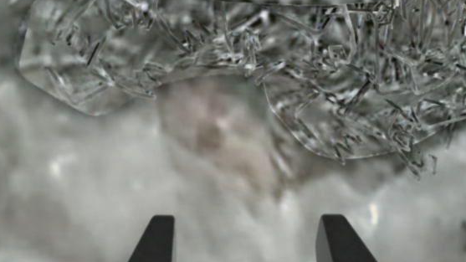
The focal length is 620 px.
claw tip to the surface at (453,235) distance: 8.5 cm.
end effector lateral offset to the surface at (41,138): Left 4.9 cm.
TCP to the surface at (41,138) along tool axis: 3.8 cm.
